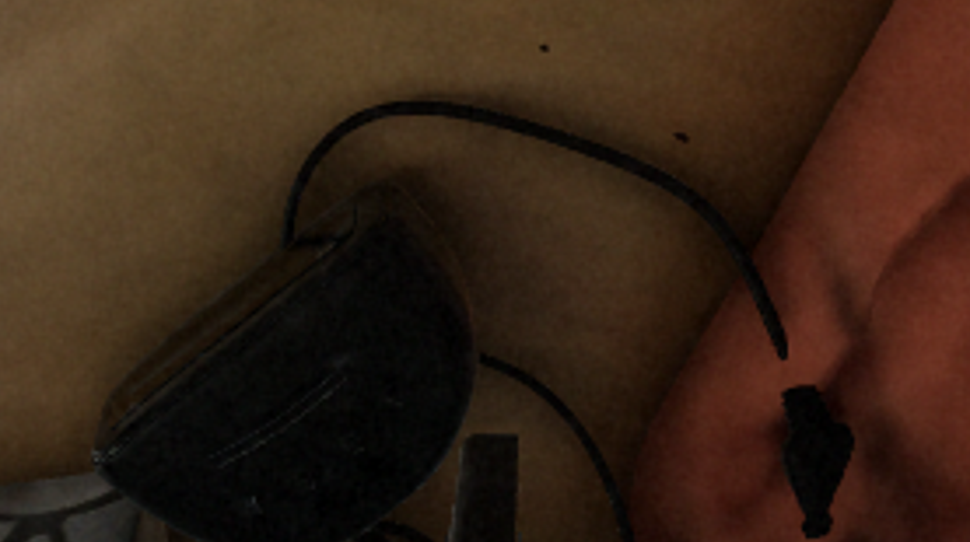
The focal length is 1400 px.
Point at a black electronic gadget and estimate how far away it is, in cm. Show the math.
Pixel: (204, 421)
Edges: (157, 519), (462, 276)
Apparent span = √((462 − 157)² + (519 − 276)²) = 390 px
True span ≈ 9.5 cm
Depth = focal length × true span / apparent span = 1400 × 9.5 / 390 = 34.1 cm
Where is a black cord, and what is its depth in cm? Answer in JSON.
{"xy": [292, 211], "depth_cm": 35.5}
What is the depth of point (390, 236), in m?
0.324
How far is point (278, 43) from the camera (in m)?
0.346
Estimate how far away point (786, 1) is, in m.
0.358
